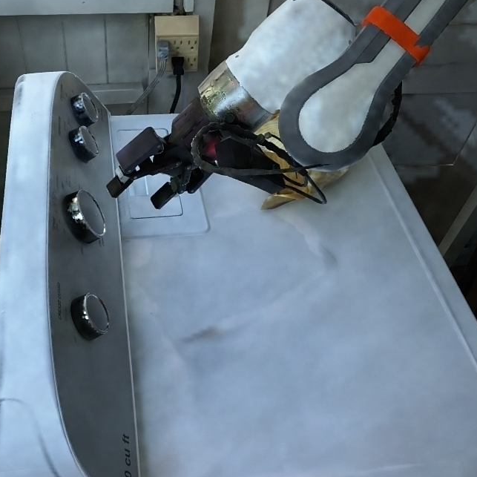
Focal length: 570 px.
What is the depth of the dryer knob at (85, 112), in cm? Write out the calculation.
Physical span ≈ 5.0 cm
Edge pixels: (77, 95), (91, 124)
Apparent span = √((91 - 77)² + (124 - 95)²) = 32 px
Depth = focal length × physical span / apparent span = 570 × 5.0 / 32 = 89.1 cm
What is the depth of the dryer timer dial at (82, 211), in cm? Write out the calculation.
Physical span ≈ 6.8 cm
Edge pixels: (73, 193), (96, 240)
Apparent span = √((96 - 73)² + (240 - 193)²) = 52 px
Depth = focal length × physical span / apparent span = 570 × 6.8 / 52 = 74.5 cm
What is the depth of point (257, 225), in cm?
92.7
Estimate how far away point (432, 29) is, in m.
0.541
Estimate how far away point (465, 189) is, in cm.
176.3
